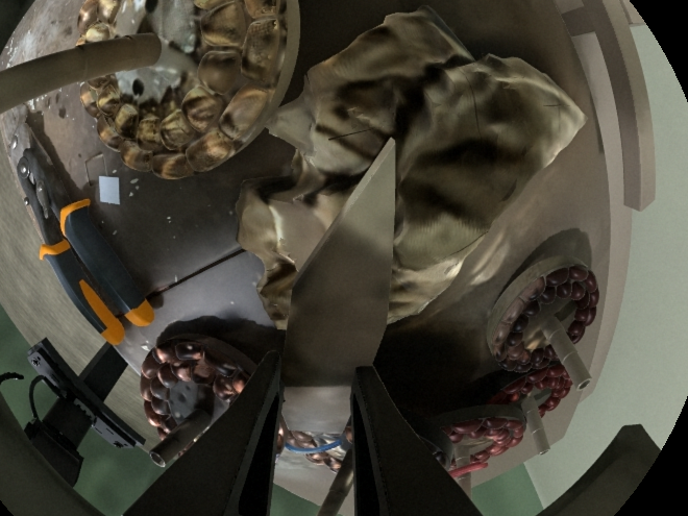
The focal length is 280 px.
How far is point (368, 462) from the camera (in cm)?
7.2
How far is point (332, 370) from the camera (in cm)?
8.7
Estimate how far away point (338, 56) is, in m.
0.099
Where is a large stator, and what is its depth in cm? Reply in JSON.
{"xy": [226, 42], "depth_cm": 8.3}
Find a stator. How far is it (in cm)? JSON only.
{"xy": [529, 305], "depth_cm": 16.3}
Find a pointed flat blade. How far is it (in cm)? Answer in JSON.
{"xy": [320, 349], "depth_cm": 7.9}
